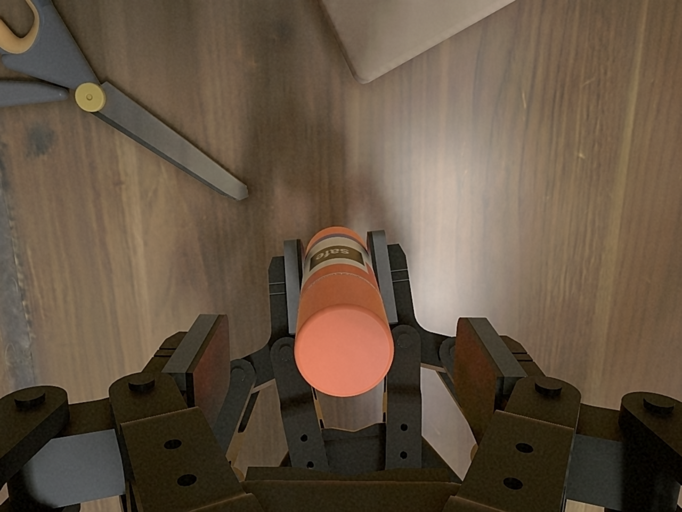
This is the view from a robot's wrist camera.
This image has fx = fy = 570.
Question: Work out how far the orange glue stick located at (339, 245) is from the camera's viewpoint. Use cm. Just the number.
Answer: 21.3

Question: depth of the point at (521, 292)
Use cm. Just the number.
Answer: 34.8

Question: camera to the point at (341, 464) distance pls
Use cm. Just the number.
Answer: 19.9

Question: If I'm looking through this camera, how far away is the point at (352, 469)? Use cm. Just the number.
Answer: 19.8

